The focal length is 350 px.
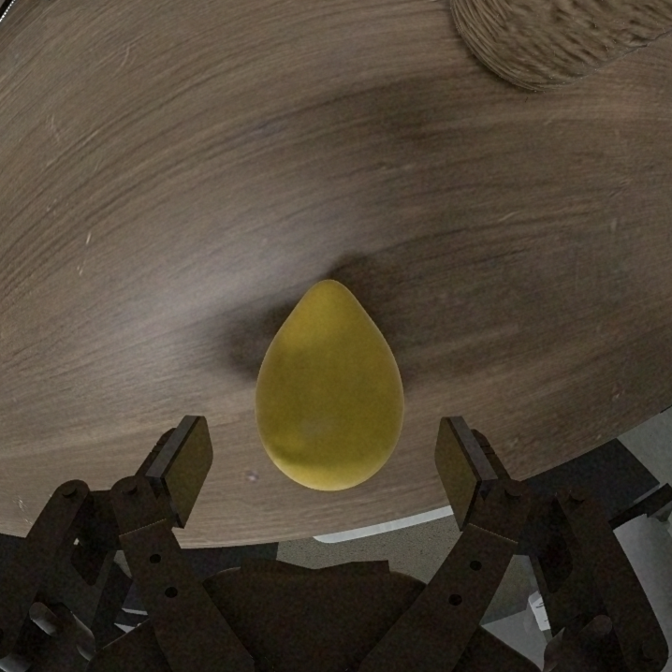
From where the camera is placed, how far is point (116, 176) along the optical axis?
5.13 inches

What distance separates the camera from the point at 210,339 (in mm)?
159

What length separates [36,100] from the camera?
0.109 metres

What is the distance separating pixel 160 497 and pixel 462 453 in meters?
0.089

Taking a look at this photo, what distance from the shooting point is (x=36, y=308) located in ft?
0.496

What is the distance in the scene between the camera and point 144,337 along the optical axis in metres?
0.158

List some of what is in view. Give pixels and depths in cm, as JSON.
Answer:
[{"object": "yellow lemon", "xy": [322, 419], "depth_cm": 10.6}]

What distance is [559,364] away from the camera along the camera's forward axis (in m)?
0.165

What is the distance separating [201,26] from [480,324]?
0.650ft

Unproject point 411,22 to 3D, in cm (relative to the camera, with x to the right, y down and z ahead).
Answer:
(3.4, -14.2, 10.8)

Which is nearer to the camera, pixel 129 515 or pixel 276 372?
pixel 129 515

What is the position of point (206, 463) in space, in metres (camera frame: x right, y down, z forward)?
(-0.047, 0.047, 0.114)

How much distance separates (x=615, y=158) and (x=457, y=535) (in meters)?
1.733

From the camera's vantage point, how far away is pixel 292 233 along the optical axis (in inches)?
5.62

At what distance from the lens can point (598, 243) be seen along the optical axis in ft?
0.465

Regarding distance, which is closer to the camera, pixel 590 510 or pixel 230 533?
pixel 590 510

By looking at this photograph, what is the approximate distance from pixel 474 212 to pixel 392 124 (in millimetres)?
53

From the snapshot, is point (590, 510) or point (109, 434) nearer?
point (590, 510)
